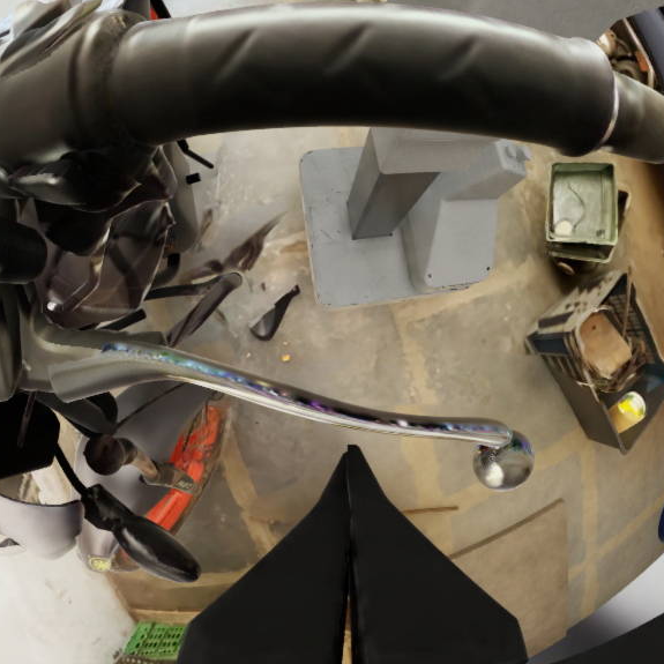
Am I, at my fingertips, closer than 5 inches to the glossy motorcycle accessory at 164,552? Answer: no
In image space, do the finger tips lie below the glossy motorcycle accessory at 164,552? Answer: no
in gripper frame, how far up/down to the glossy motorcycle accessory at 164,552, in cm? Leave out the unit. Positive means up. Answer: -23.8
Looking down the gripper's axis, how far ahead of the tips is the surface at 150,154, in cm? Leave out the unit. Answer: 1.6
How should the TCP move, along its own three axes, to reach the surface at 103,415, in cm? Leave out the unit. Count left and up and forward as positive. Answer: 28.7, -15.6, 18.9
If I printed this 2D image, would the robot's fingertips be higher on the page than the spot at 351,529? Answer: yes
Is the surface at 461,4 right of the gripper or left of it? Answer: right
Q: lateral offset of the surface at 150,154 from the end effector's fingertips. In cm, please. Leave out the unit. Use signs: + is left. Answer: 6.0
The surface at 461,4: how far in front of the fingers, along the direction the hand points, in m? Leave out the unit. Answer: 0.192
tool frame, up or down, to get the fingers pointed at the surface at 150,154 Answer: up
